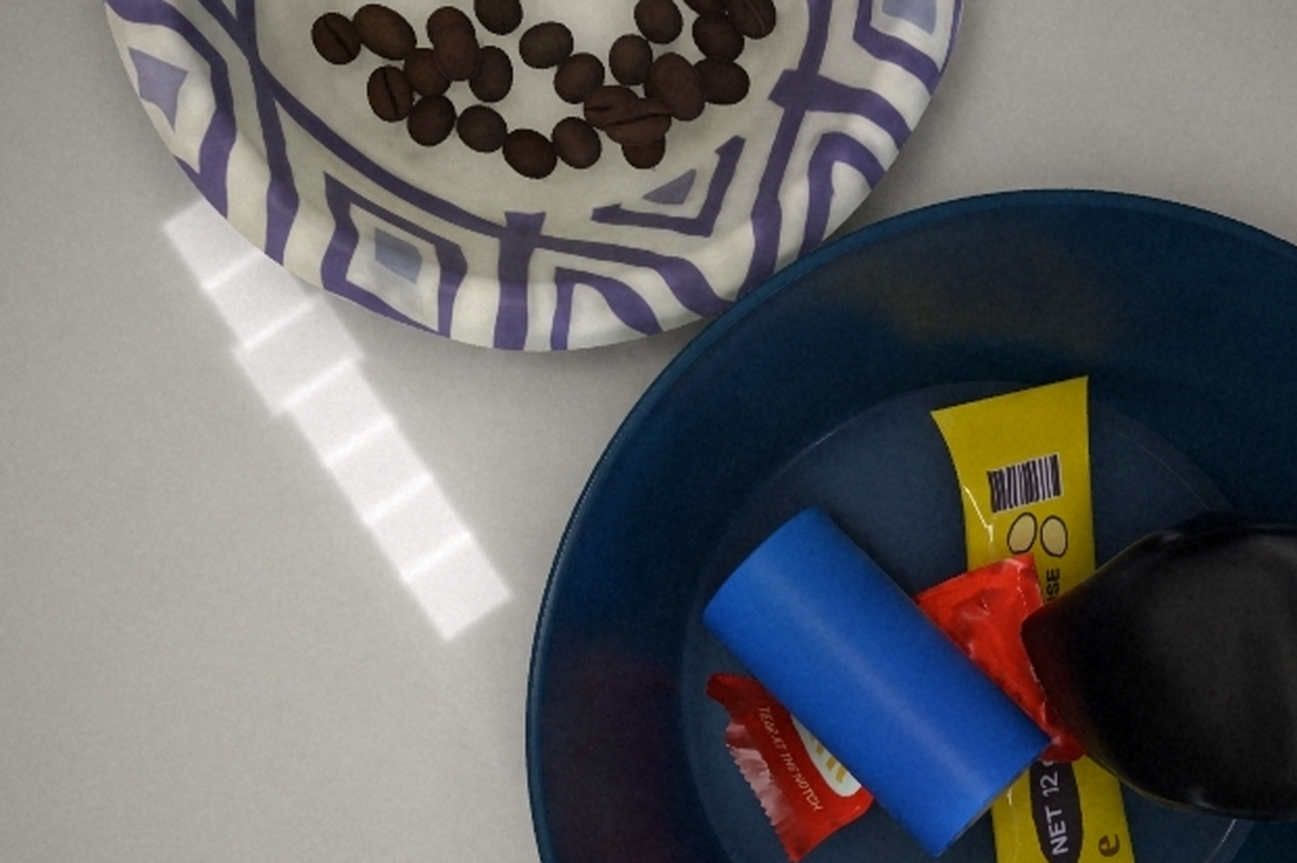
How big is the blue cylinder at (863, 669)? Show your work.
Real size ≈ 6.0 cm
Endpoints: (748, 554), (996, 802)
Apparent size = √((996 − 748)² + (802 − 554)²) = 351 px
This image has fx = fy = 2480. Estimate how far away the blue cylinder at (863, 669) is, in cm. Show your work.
Distance = focal length × real size / apparent size = 2480 × 6.0 / 351 = 42.4 cm
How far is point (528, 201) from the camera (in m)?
0.461
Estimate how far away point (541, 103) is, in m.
0.463
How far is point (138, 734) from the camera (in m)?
0.464
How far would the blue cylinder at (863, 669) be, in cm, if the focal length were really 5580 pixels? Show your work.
Distance = focal length × real size / apparent size = 5580 × 6.0 / 351 = 95.4 cm
